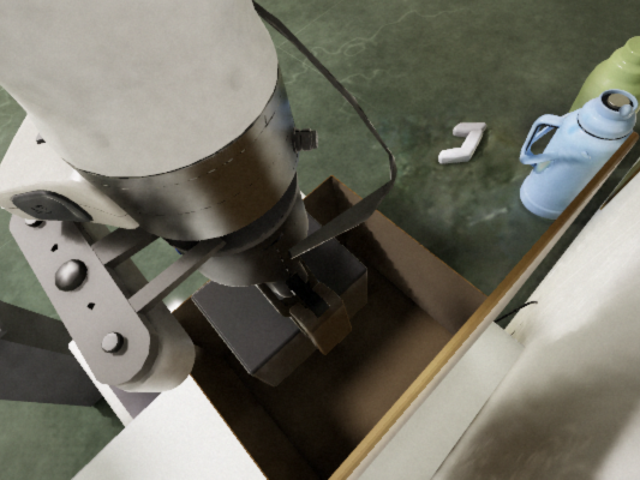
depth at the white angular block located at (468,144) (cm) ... 121
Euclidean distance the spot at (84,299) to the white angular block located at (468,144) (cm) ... 124
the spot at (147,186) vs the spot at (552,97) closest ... spot at (147,186)
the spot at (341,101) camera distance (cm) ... 143
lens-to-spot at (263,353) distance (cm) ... 29
